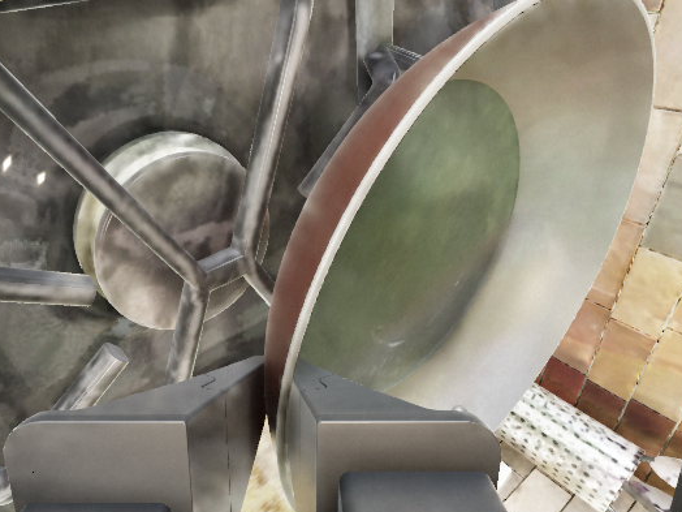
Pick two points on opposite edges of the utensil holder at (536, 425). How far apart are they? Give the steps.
True size ~ 8.1 cm
Edges: (549, 474), (590, 417)
Apparent size = sqrt((590 - 549)**2 + (474 - 417)**2) = 70 px
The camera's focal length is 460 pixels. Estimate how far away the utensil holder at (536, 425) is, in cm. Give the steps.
Depth = focal length * true size / apparent size = 460 * 8.1 / 70 = 53.2 cm
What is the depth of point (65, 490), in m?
0.07
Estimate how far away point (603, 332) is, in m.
0.53
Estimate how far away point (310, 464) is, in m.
0.08
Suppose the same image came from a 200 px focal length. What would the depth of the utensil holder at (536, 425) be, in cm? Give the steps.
Depth = focal length * true size / apparent size = 200 * 8.1 / 70 = 23.1 cm
